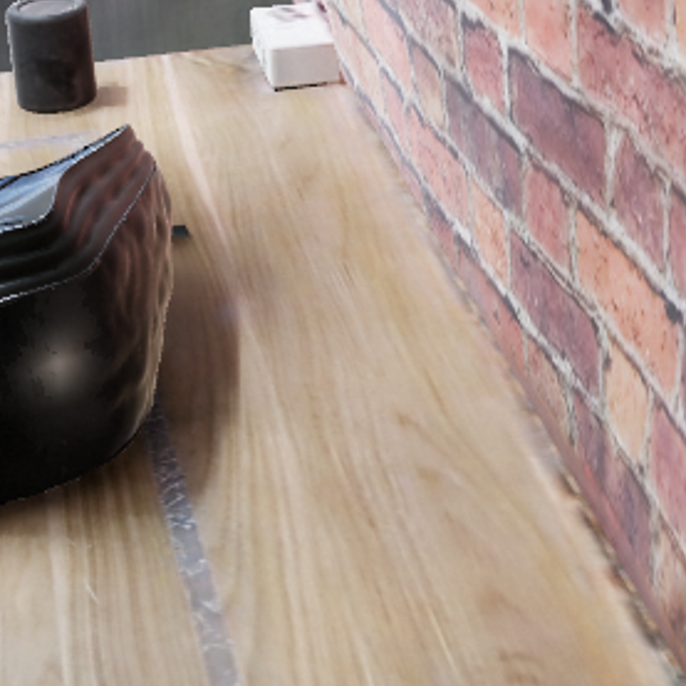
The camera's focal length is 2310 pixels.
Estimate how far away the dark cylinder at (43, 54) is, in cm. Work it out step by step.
Actual size ≈ 8.2 cm
Edge pixels: (10, 58), (91, 50)
Size in the image = √((91 - 10)² + (58 - 50)²) = 81 px
Depth = focal length × actual size / size in the image = 2310 × 8.2 / 81 = 233.9 cm
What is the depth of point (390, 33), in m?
1.993
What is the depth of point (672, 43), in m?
1.331
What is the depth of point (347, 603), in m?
1.431
